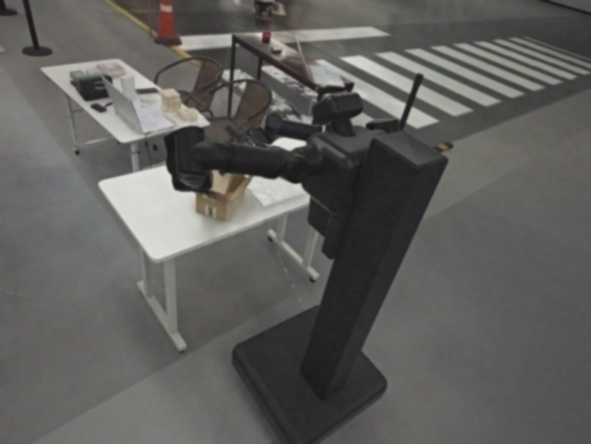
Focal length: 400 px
[request] How far away does the laptop at (156, 121) sit from the point where this was shot? Reply in plain English.
[reply] About 2.53 m from the camera.
[request] Pixel (204, 347) or pixel (258, 240), which one's closer? Reply in plain English.
[reply] It looks like pixel (204, 347) is nearer.
[request] So how far away from us is pixel (441, 280) in this picture? Reply in plain English.
[reply] 2.87 m.
[request] Which is the more faraway one, pixel (385, 140) or pixel (414, 271)? Reply in plain English.
[reply] Pixel (414, 271) is further away.
[request] Say the depth of pixel (413, 157). Reply in plain English.
[reply] Maybe 1.06 m.
